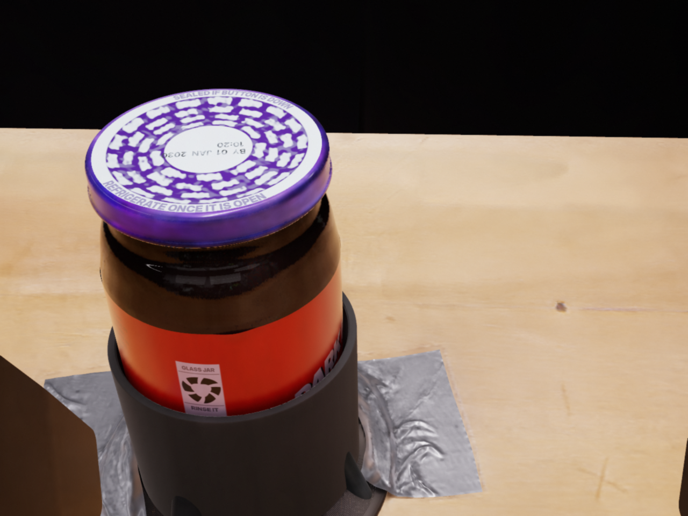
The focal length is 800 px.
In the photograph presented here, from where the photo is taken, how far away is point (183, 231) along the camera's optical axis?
193mm

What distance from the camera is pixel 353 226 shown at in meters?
0.41

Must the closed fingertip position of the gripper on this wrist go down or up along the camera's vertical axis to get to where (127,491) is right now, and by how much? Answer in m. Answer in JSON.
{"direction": "down", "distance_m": 0.056}

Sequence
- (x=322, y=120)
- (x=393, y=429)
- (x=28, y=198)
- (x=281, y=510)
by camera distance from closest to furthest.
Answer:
(x=281, y=510), (x=393, y=429), (x=28, y=198), (x=322, y=120)

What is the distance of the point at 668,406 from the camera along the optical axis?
0.32m

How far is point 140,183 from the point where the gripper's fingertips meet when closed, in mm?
127

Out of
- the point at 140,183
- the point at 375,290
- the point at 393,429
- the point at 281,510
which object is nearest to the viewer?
the point at 140,183

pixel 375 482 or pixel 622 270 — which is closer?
pixel 375 482

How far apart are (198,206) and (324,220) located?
0.04 m

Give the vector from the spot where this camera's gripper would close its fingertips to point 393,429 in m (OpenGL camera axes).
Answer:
(0.013, -0.040, -0.208)

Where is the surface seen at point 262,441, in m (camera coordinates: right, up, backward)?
(-0.024, -0.054, -0.235)

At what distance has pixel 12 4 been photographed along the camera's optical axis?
28.07 inches

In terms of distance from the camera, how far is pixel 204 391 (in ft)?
0.74

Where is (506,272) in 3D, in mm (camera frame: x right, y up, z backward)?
(78, -7, -383)

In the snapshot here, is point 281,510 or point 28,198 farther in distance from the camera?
point 28,198

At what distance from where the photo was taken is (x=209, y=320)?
0.21 metres

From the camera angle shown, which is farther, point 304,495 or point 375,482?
point 375,482

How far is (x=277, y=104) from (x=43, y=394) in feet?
0.53

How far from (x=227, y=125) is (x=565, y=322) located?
0.20 metres

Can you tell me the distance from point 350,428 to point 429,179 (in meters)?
0.21

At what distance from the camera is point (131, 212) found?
0.637ft

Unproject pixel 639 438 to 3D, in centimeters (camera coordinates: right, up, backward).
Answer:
(11.3, -6.9, -30.7)

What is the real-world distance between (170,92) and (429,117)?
253mm

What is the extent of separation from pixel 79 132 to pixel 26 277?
5.24 inches

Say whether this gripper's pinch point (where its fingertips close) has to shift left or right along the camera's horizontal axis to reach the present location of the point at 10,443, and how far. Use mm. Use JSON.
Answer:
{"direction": "left", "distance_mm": 37}

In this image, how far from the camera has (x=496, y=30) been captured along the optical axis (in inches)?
28.52

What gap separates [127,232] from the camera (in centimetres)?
19.9
